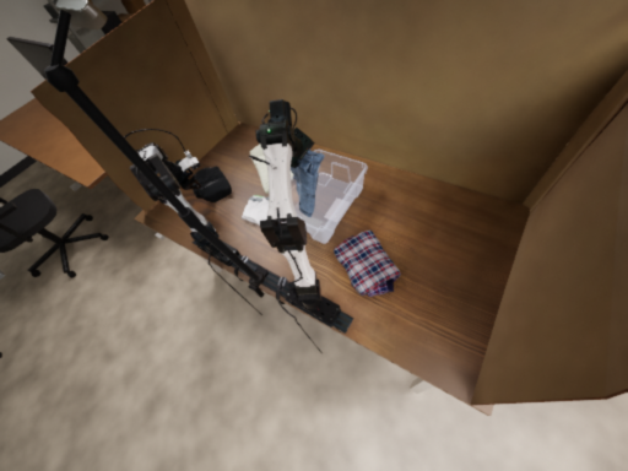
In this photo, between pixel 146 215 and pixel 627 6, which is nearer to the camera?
pixel 627 6

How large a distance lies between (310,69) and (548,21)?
2.554 ft

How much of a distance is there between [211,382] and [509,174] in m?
1.85

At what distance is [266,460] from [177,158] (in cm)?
163.2

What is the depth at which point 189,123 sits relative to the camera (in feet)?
4.86

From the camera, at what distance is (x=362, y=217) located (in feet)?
4.01

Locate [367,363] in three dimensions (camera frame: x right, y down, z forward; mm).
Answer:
(302, 725, 1582)

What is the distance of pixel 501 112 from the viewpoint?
902 millimetres

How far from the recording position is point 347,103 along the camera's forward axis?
3.931ft

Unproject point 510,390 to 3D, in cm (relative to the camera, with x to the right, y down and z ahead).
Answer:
(42.3, 33.3, 60.1)

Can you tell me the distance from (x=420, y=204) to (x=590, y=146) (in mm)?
542

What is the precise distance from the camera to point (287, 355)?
1678 mm

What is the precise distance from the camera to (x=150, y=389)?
5.585 ft

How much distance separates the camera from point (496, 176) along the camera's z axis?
43.02 inches

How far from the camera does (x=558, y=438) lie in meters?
1.29

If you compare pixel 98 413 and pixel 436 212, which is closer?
pixel 436 212

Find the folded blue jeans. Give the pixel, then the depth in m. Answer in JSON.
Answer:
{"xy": [308, 162], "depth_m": 0.890}

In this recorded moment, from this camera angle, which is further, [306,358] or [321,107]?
[306,358]

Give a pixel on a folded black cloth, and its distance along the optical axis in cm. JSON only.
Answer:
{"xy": [207, 182], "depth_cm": 145.3}
